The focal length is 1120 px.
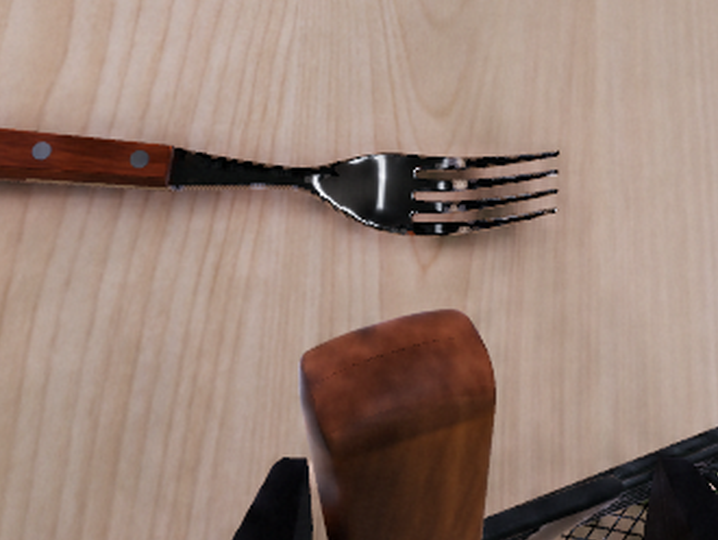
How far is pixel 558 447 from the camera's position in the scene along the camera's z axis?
0.291 meters

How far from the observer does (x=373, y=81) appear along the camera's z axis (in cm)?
32.3

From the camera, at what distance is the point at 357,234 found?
309 millimetres

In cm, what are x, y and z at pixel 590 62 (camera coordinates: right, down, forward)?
(6.8, -6.1, 32.3)

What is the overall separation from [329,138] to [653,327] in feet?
0.340

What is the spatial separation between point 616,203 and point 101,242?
14.3 centimetres

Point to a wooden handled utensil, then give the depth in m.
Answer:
(390,421), 0.087 m

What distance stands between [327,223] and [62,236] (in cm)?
7.3

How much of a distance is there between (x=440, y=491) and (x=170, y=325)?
21.4cm

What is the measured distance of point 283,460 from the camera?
0.117 metres

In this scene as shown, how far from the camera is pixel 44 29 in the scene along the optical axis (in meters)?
0.330

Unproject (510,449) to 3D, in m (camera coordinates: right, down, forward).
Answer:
(0.039, 0.045, 0.291)

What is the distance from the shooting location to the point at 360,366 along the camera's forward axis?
8.8 cm

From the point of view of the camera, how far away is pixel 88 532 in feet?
0.947

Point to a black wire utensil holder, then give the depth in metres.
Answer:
(525, 523), 0.137 metres

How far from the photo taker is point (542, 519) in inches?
5.39
